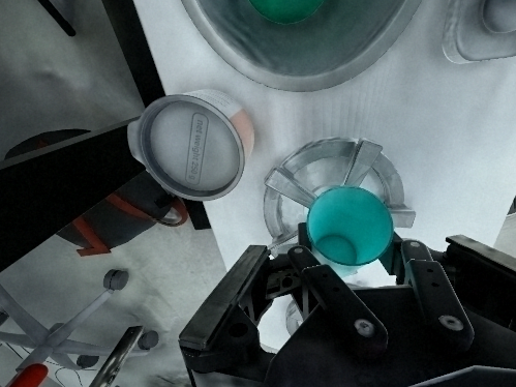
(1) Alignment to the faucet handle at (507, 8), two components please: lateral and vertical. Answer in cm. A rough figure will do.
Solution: 9 cm right and 13 cm up
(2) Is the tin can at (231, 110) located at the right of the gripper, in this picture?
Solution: Nope
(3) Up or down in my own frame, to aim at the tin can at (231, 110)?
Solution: Up
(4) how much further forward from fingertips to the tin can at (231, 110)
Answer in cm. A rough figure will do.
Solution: 2 cm
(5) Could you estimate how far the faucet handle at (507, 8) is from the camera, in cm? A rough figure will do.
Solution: 13 cm
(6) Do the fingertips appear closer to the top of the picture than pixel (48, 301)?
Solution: Yep
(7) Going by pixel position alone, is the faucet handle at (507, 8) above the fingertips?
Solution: Yep
